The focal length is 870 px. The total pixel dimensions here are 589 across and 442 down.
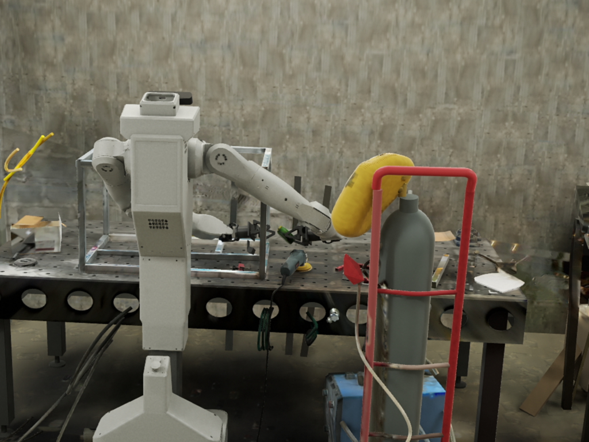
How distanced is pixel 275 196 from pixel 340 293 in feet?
2.012

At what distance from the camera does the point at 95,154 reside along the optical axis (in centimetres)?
327.3

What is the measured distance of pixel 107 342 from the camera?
375.9cm

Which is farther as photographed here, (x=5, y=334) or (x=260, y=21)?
(x=260, y=21)

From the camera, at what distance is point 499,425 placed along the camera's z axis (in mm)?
4273

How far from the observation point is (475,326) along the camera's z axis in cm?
367.4

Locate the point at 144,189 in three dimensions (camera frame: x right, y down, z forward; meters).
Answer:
(-0.539, -0.112, 3.106)

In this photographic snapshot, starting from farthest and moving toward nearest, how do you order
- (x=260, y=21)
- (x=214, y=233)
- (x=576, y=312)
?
(x=260, y=21), (x=576, y=312), (x=214, y=233)

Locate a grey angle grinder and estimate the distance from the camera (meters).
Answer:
(301, 265), 3.880 meters

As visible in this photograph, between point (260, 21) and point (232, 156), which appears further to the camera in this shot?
point (260, 21)

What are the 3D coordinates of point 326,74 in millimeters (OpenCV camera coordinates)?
(195, -876, 5184)

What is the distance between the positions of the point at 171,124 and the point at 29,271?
1.159 metres

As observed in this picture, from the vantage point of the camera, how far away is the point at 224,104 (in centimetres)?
526.0

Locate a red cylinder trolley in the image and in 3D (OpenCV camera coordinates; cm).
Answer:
[471, 186], at (61.4, -12.0, 299.8)

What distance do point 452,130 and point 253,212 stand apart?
4.335ft

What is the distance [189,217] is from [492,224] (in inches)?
100.75

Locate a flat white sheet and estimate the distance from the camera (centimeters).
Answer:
(502, 283), 382.6 centimeters

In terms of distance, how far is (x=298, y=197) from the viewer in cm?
330.9

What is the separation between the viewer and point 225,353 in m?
5.023

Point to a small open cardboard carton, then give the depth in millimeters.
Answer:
(31, 234), 4005 millimeters

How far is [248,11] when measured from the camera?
5.115 metres
